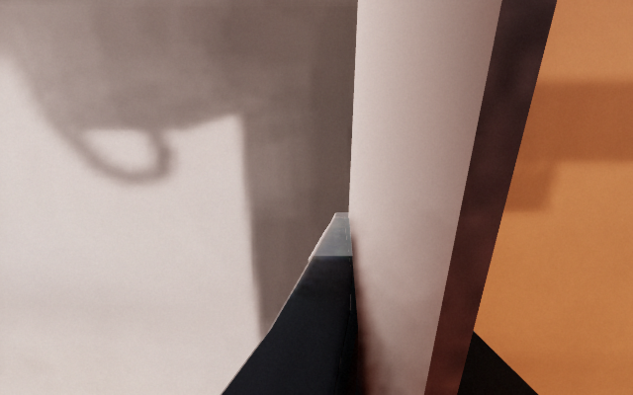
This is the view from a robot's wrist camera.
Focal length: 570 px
measured depth of the spot at pixel (97, 94) (mm): 133
the spot at pixel (174, 95) z-depth (mm): 134
range to the spot at pixel (72, 130) (mm): 139
the spot at pixel (5, 387) z-depth (mm): 201
extra depth of the spot at pixel (170, 366) over the spot at pixel (522, 17) (mm): 177
est. distance the spot at pixel (72, 130) to the spot at pixel (580, 294) (mm): 118
the spot at pixel (5, 387) ↔ the spot at pixel (174, 95) distance (mm): 136
spatial distance the spot at pixel (97, 94) to the spot at pixel (522, 17) (mm): 131
